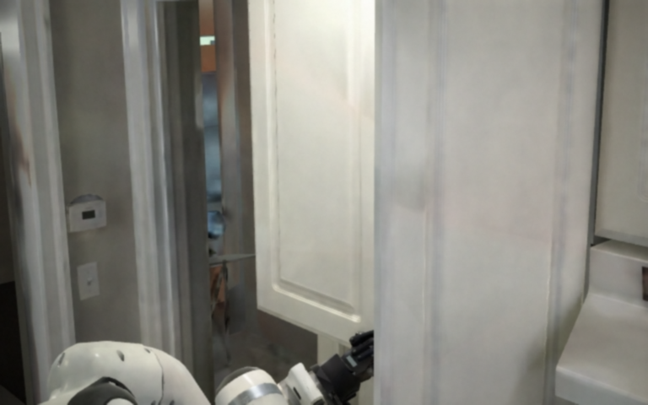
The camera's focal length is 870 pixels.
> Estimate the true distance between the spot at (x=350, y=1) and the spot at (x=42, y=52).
About 1.28 metres
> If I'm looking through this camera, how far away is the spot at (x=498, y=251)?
About 1.05 metres
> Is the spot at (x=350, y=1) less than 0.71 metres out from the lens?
No
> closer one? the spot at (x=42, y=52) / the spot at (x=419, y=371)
The spot at (x=419, y=371)
